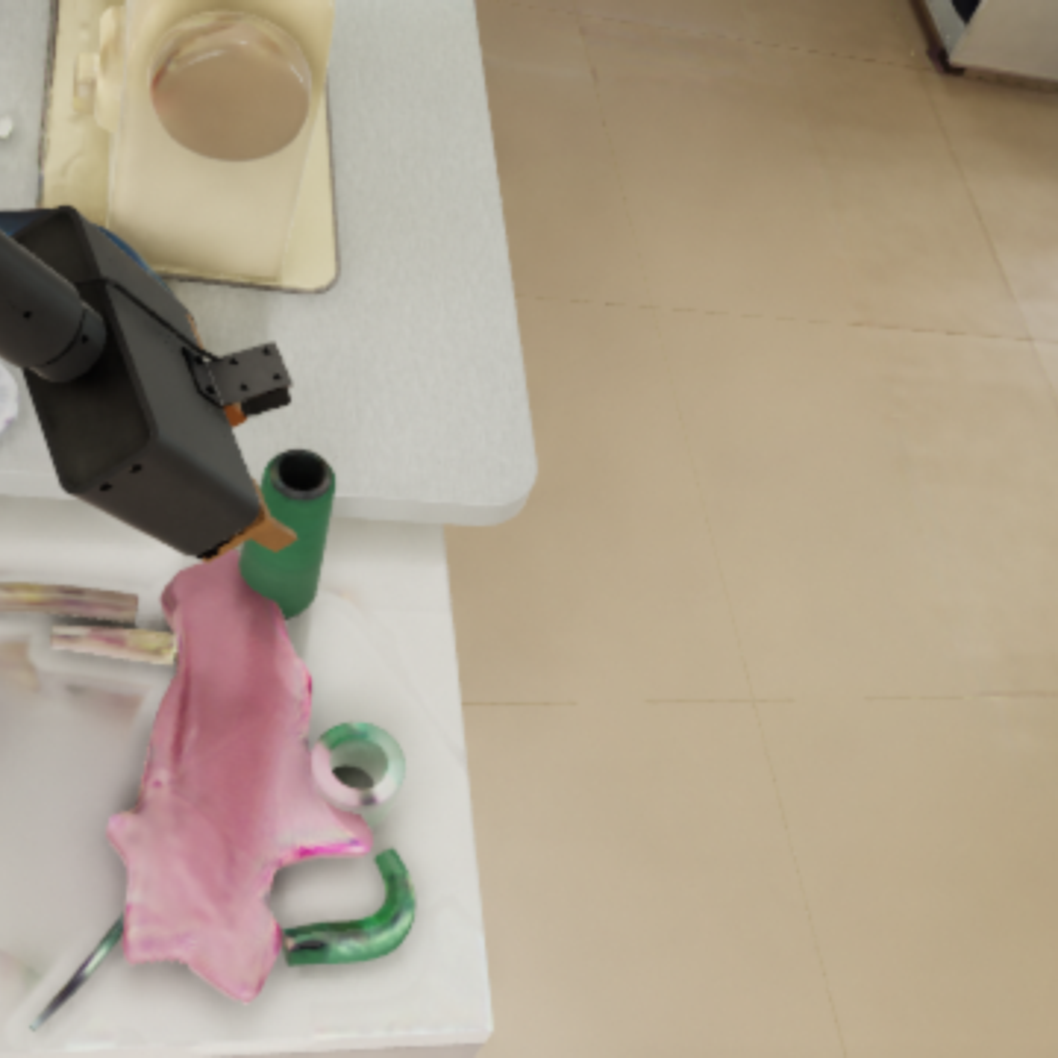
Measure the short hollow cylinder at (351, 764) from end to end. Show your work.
Real size ≈ 4.9 cm
Endpoints: (315, 746), (399, 788)
Size in pixels = √((399 - 315)² + (788 - 746)²) = 94 px
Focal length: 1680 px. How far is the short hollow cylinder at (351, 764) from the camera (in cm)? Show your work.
Depth = focal length · real size / size in pixels = 1680 · 4.9 / 94 = 87.6 cm
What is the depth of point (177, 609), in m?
0.91
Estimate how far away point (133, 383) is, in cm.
70.5
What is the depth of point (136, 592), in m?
0.93
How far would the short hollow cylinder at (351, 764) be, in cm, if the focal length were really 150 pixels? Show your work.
Depth = focal length · real size / size in pixels = 150 · 4.9 / 94 = 7.8 cm
